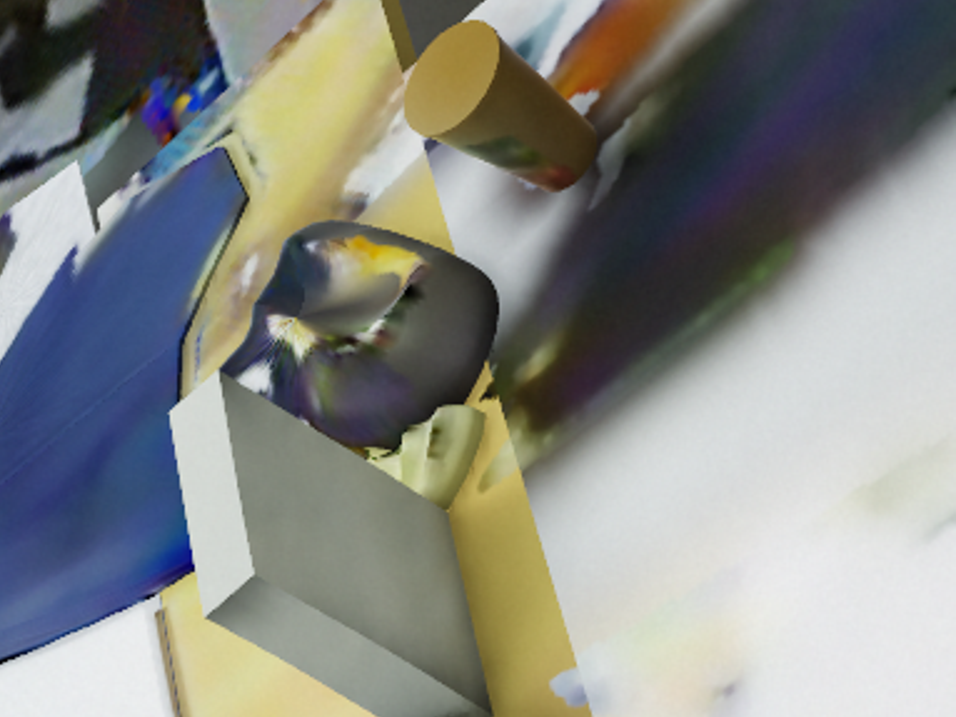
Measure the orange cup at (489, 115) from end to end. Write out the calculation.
Actual size ≈ 14.8 cm
Edge pixels: (424, 50), (563, 189)
Size in pixels = √((563 - 424)² + (189 - 50)²) = 197 px
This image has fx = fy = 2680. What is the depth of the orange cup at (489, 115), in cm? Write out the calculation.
Distance from the camera = focal length · actual size / size in pixels = 2680 · 14.8 / 197 = 201.3 cm
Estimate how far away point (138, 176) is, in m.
2.456
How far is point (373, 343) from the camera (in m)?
1.988
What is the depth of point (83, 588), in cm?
223.6
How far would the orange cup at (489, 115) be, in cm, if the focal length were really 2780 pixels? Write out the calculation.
Distance from the camera = focal length · actual size / size in pixels = 2780 · 14.8 / 197 = 208.9 cm
